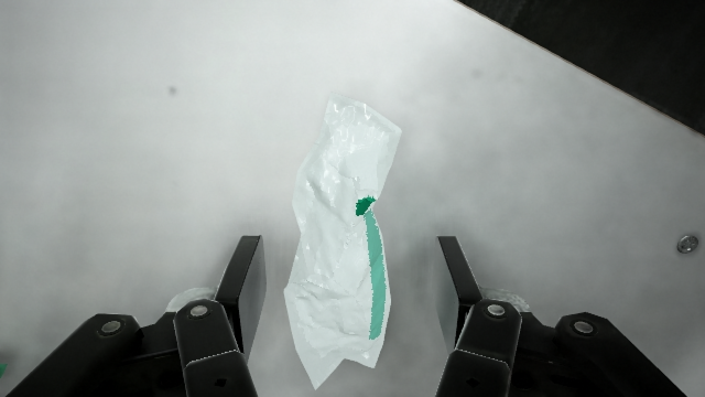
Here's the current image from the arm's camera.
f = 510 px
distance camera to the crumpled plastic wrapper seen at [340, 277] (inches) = 6
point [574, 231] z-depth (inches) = 7
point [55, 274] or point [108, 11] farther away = point [55, 274]
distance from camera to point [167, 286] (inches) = 7
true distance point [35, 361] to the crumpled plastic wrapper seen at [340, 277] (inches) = 5
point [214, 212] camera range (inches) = 7
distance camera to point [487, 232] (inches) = 7
